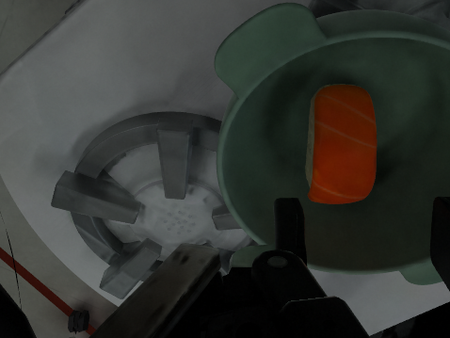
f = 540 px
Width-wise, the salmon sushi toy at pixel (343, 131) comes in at 3.1 cm.
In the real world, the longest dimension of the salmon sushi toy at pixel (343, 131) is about 5.5 cm.
